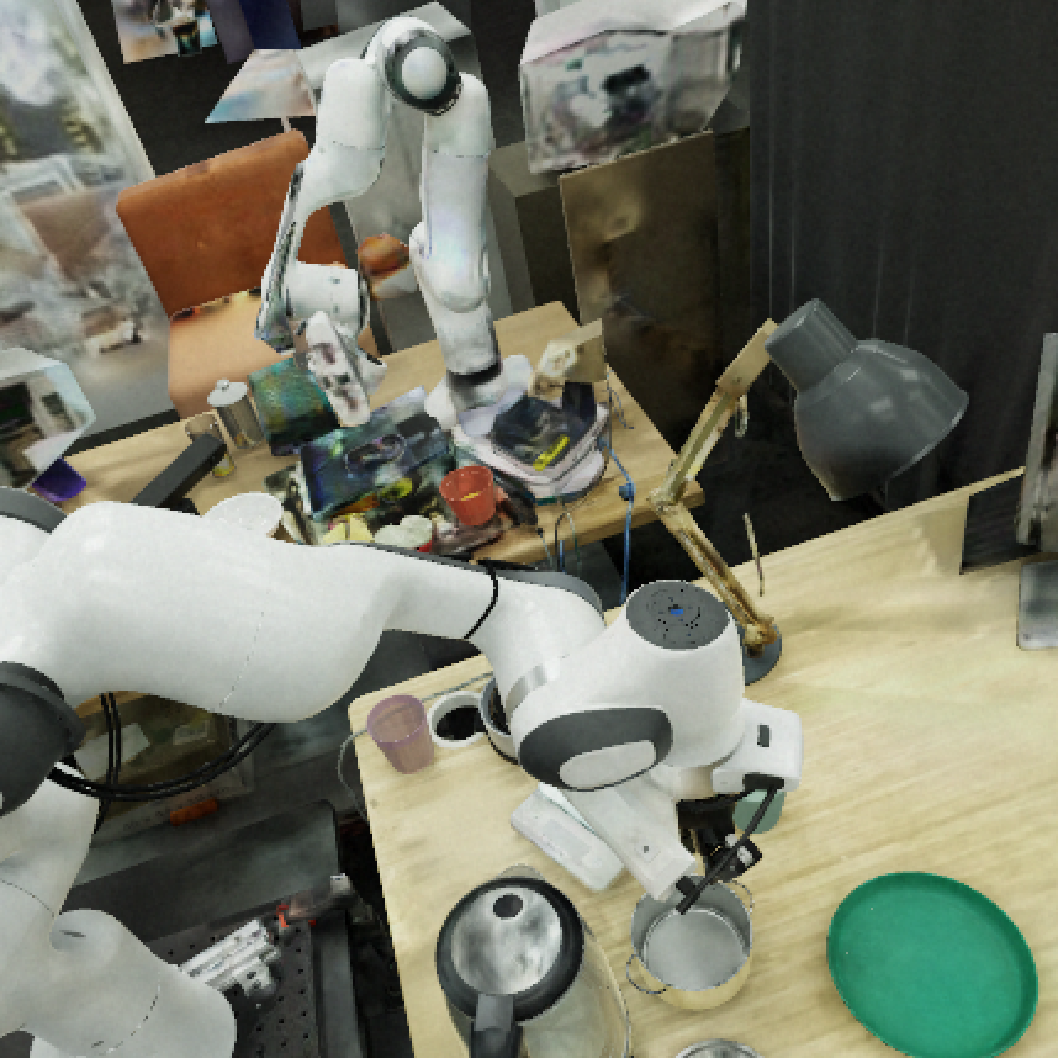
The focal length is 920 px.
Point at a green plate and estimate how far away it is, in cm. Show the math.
Position in the image: (913, 987)
Edges: (893, 1047), (972, 888)
Apparent size = √((972 − 893)² + (1047 − 888)²) = 178 px
Physical size ≈ 17.9 cm
Distance = focal length × physical size / apparent size = 920 × 17.9 / 178 = 92.5 cm
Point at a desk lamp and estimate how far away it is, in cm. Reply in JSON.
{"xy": [881, 408], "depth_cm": 76.9}
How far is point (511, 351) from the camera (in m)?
2.025
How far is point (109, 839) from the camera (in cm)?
201.5
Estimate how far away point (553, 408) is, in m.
1.700
